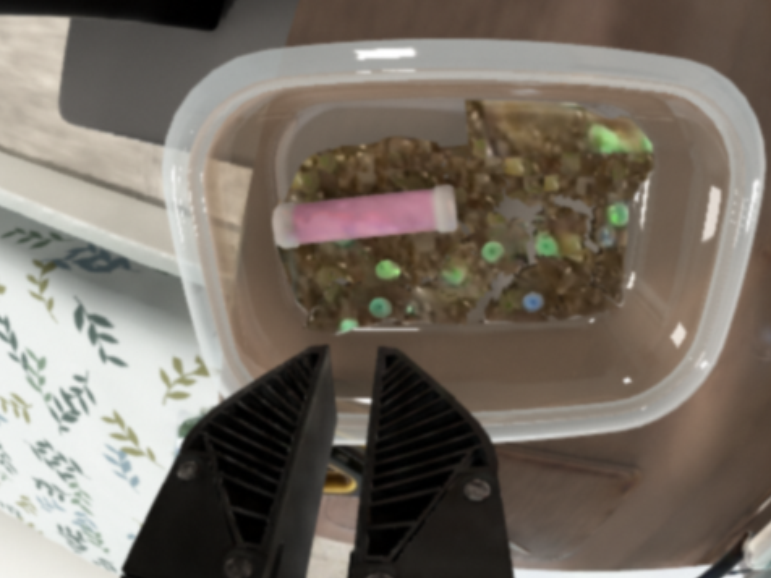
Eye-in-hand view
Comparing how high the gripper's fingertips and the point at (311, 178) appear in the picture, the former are lower.
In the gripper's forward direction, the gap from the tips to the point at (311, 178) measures 0.04m.
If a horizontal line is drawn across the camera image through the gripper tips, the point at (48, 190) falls above it.
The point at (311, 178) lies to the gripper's left.
